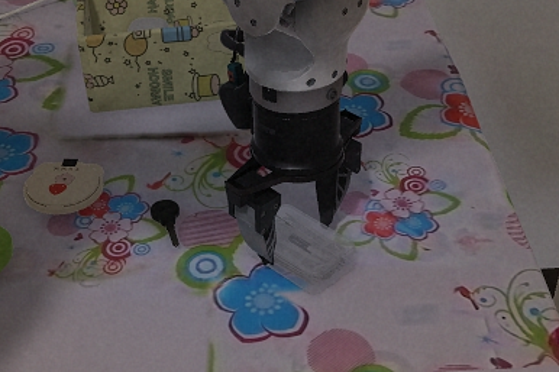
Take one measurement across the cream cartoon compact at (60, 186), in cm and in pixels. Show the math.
Real size ≈ 7.9 cm
Edge pixels: (23, 186), (102, 186)
Size in pixels = 102 − 23 = 79 px
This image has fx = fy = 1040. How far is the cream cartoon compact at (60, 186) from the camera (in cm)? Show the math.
Depth = focal length × real size / size in pixels = 1040 × 7.9 / 79 = 104.0 cm
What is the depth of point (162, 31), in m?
1.096
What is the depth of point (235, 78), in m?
0.885
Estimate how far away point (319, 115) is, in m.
0.816
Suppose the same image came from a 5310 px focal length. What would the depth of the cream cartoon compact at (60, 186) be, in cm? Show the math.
Depth = focal length × real size / size in pixels = 5310 × 7.9 / 79 = 531.0 cm
